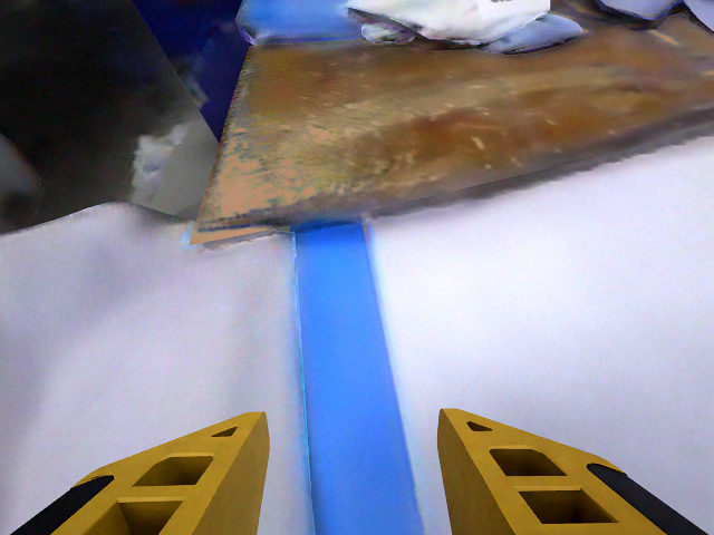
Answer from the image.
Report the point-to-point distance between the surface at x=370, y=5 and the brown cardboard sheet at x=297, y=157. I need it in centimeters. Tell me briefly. Looks like 27.0 centimetres.
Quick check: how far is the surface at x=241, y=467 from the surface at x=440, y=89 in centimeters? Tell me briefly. Roughly 36.0 centimetres in a straight line.
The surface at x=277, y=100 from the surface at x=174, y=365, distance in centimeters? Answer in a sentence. It's about 29.3 centimetres.
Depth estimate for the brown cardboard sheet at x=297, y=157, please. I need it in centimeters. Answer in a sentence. The camera is 30.3 centimetres from the brown cardboard sheet at x=297, y=157.
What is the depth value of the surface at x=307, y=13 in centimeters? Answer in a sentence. I'd estimate 45.3 centimetres.
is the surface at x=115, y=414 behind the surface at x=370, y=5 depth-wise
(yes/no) No.
